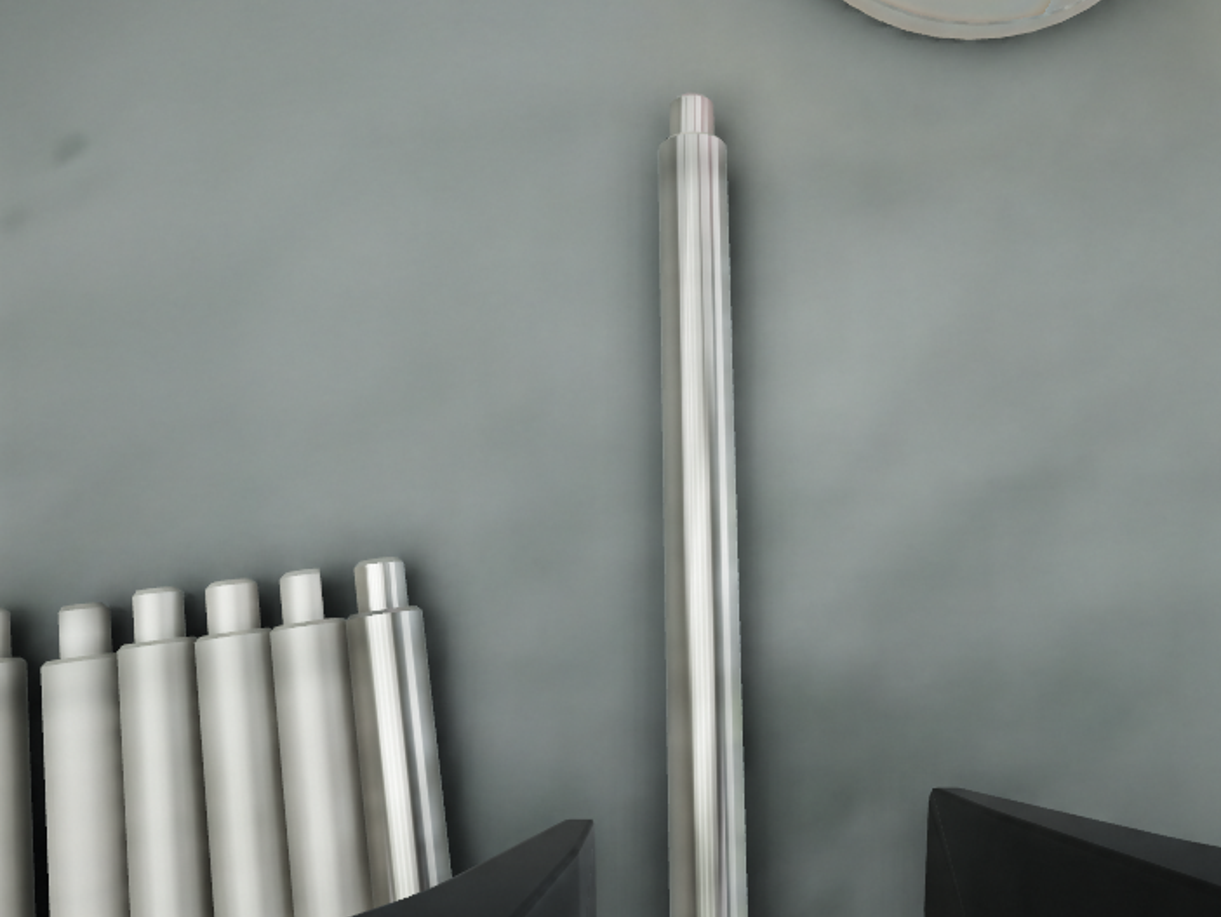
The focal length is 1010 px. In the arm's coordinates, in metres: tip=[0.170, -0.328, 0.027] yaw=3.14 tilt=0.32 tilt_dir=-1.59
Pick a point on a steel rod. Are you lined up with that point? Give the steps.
Steel rod: pixel (701, 778)
Spot straight below the gripper: (746, 835)
Offset right in the picture ~ -0.005 m
Offset up in the picture ~ 0.007 m
Picture right, in the arm's axes = (cos(yaw), sin(yaw)) = (cos(3.14), sin(3.14)) = (-1.000, 0.002)
Picture up, in the arm's axes = (-sin(yaw), cos(yaw)) = (-0.002, -1.000)
Move = offset right * picture right + offset up * picture up = -0.005 * (-1.000, 0.002) + 0.007 * (-0.002, -1.000) = (0.005, -0.007) m
Target = tip + move = (0.170, -0.328) + (0.005, -0.007) = (0.175, -0.335) m
Length of the move = sqrt(0.005**2 + (-0.007)**2) = 0.009 m
Lined up (within 0.02 m)? 0.009 < 0.02, so yes
